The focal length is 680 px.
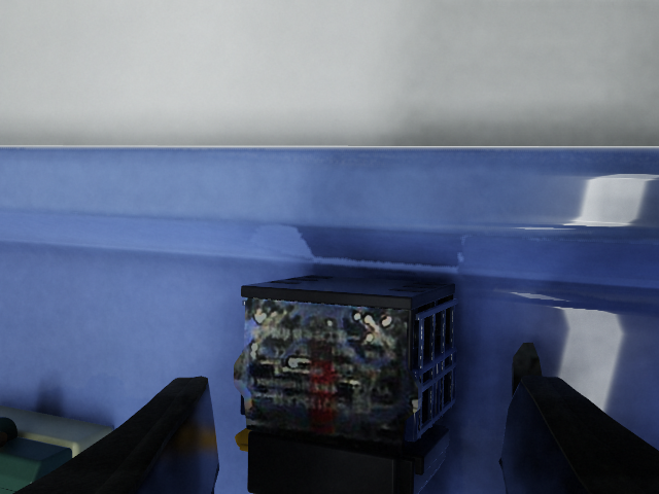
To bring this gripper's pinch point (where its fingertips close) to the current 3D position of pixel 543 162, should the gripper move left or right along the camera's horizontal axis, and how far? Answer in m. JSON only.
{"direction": "right", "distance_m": 0.025}

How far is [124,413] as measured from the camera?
0.180 m

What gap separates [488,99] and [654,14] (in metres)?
0.034

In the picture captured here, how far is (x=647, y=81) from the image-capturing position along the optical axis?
13.0 cm

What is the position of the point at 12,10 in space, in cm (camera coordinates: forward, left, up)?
(19.0, 8.8, 6.5)

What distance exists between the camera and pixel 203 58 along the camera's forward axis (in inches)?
6.58

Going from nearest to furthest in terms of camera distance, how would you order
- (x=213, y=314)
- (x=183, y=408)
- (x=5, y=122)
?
(x=183, y=408) → (x=213, y=314) → (x=5, y=122)

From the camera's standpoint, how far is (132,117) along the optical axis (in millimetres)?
177

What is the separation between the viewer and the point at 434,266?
13.7 centimetres

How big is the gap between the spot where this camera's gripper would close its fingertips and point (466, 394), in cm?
2.8

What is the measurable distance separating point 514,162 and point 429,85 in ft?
0.148

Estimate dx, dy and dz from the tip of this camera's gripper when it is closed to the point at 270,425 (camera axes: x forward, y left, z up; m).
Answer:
(0.000, 0.019, -0.002)

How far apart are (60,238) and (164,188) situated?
5.4 cm

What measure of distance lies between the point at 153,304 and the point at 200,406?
0.211 ft

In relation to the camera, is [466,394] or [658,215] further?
[466,394]

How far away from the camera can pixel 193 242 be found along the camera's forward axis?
0.151 meters

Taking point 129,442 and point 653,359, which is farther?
point 653,359

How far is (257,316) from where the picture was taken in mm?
126

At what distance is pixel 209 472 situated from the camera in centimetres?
12.3

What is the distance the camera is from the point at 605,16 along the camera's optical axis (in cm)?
13.2

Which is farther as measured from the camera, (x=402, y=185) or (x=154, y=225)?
(x=154, y=225)

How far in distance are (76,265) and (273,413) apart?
0.085m

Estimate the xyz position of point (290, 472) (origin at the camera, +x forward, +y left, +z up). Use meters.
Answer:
(0.124, 0.007, -0.041)

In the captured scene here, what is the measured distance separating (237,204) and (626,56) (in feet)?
0.261

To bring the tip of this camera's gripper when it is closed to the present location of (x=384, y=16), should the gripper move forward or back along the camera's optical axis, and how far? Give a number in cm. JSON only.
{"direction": "forward", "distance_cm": 2.3}

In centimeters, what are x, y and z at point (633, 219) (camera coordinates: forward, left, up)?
(10.0, -4.5, 0.4)

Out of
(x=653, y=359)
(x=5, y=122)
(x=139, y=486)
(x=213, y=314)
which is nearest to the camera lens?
(x=139, y=486)
